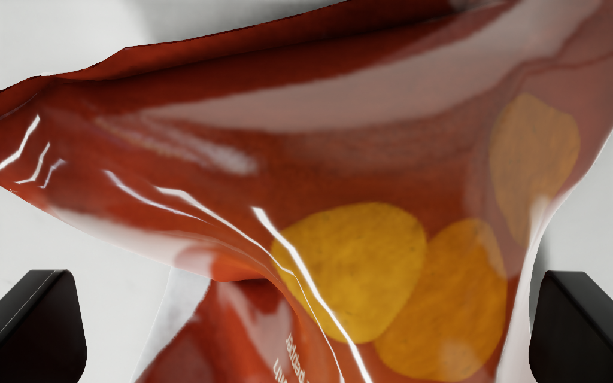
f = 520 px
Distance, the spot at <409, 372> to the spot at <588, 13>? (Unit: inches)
2.7

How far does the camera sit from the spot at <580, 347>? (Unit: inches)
3.2

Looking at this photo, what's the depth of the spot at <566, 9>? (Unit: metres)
0.090

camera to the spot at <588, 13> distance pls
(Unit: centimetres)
8.9

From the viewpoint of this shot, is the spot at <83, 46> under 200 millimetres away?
yes

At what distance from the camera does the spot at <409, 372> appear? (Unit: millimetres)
79

